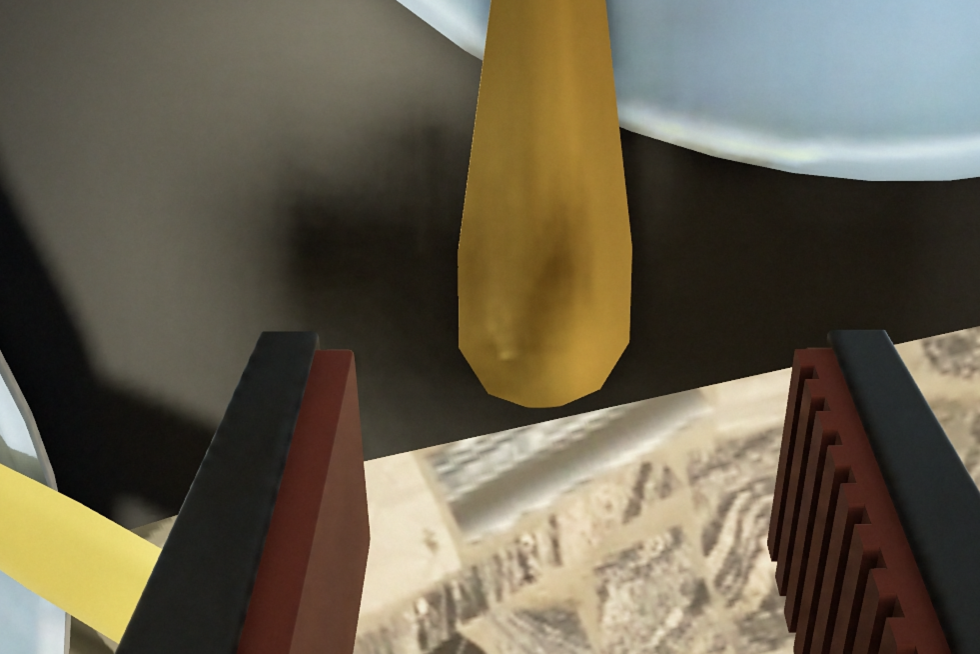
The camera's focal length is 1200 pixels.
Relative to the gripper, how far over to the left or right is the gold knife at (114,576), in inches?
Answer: Left 2.3 inches
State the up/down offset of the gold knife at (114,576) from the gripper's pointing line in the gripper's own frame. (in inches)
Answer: Down 1.9 inches
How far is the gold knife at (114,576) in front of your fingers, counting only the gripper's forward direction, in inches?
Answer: Approximately 1.4 inches
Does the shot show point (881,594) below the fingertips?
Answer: Yes
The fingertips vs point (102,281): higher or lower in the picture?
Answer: Lower
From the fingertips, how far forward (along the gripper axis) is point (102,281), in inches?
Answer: Approximately 2.7 inches
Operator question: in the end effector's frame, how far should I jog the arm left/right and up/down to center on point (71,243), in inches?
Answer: Left 2.7 inches, down 0.7 inches
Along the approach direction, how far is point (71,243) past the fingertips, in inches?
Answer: Approximately 2.8 inches
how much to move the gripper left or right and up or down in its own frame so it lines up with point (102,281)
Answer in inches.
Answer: Left 2.6 inches, down 1.0 inches
